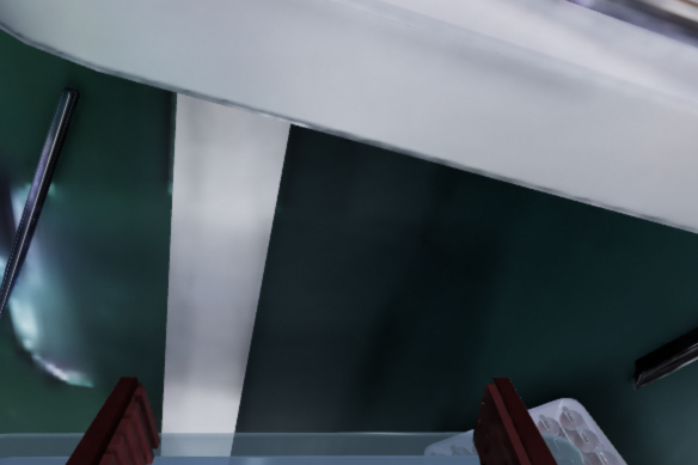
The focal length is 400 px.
How far forward of the tool tip is the dark pen near x=35, y=202, along the tool axis?
around 7 cm

Does the dark pen near x=35, y=202 lie left or right of the jaws?
left

